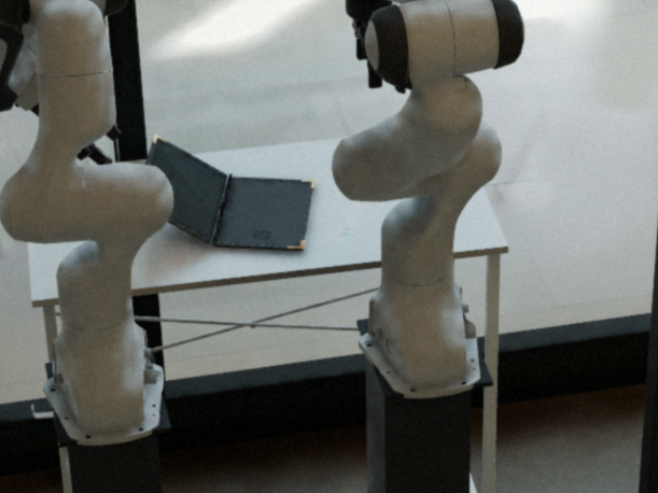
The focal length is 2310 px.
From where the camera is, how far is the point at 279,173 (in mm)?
4120

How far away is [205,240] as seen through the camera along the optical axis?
12.854 ft

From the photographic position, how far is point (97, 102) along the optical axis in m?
3.31

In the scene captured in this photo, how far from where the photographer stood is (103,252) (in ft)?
11.09

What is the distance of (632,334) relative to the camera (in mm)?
4710

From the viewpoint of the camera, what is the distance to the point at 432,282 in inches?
138.96

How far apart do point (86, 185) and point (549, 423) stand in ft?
5.36

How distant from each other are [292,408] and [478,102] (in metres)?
1.57

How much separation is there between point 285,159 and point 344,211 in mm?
200

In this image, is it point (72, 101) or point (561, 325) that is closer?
point (72, 101)

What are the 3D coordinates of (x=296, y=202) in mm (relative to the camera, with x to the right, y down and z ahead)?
(-56, -76, 4027)

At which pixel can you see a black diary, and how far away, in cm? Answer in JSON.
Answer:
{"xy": [265, 211], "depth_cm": 400.7}

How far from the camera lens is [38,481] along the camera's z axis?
14.996 ft

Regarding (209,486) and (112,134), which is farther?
(209,486)

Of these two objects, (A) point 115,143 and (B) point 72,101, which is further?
(A) point 115,143

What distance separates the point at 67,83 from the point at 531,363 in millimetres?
1672

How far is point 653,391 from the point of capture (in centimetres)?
297.6

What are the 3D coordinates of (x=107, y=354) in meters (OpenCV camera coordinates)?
(-0.333, 0.163, 3.460)
